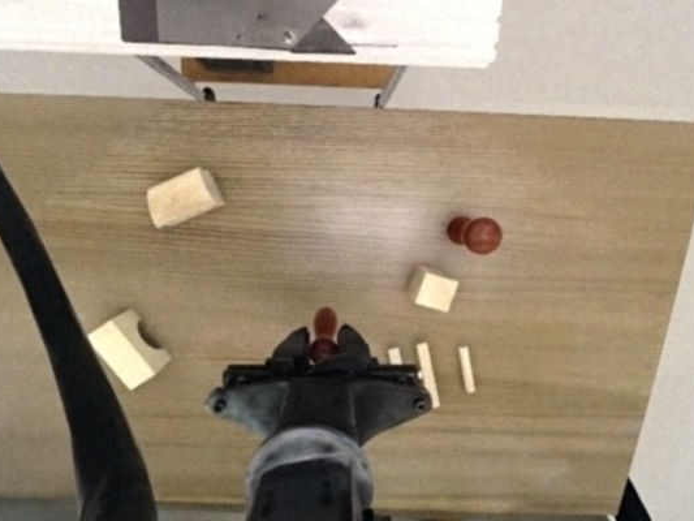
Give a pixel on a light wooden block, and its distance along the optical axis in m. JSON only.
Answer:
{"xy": [202, 186], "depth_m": 0.249}

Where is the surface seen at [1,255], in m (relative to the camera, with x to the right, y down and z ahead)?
(-0.314, -0.004, 0.282)

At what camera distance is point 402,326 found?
311mm

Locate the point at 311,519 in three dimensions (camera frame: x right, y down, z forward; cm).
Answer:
(-0.9, 6.5, 8.1)

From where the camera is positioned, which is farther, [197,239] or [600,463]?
[600,463]

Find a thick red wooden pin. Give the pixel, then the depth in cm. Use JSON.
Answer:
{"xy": [461, 227], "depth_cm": 26.9}

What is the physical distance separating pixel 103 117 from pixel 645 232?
0.484 metres

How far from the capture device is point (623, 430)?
0.342 meters

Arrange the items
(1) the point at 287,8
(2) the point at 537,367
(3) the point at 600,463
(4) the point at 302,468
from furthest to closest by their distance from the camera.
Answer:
(3) the point at 600,463 > (2) the point at 537,367 > (1) the point at 287,8 > (4) the point at 302,468

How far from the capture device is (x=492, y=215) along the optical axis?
11.55 inches

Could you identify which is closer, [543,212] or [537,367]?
[543,212]

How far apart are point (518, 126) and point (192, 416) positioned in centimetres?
40.8

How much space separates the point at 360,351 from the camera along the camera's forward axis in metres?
0.163

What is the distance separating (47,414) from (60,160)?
9.90 inches

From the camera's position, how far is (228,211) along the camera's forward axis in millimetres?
283

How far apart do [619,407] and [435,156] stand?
1.031 ft

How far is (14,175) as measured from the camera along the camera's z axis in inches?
10.60

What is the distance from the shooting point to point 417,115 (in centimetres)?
27.4

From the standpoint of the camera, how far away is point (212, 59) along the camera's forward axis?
2.210ft

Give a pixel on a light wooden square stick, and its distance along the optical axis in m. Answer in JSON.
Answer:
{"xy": [421, 345], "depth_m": 0.304}
